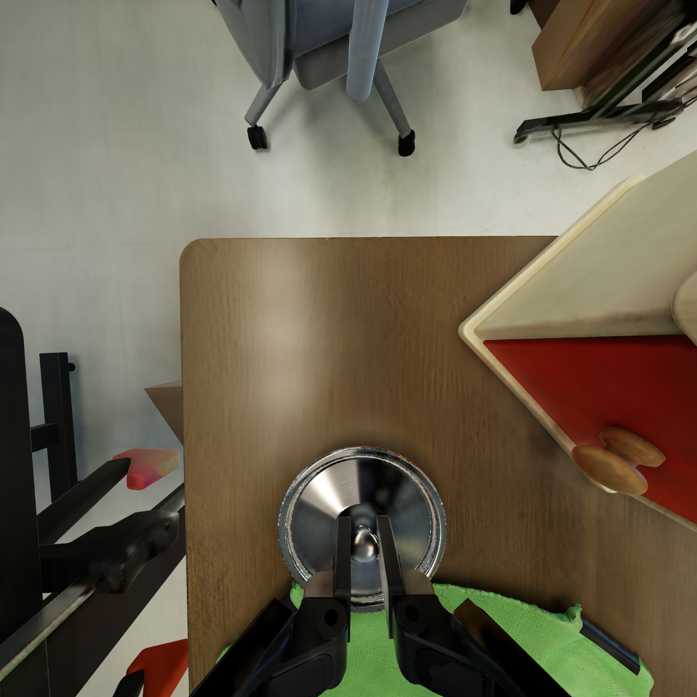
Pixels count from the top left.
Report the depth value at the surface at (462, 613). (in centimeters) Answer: Close to 7.5 centimeters.
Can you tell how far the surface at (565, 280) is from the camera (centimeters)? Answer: Its depth is about 10.1 centimeters.
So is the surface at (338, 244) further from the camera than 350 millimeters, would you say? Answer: No.
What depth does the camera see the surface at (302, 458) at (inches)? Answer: 6.0 inches from the camera.
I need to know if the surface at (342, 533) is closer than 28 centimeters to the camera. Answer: Yes.
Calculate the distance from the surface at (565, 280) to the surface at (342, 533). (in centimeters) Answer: That's roughly 16.2 centimeters.
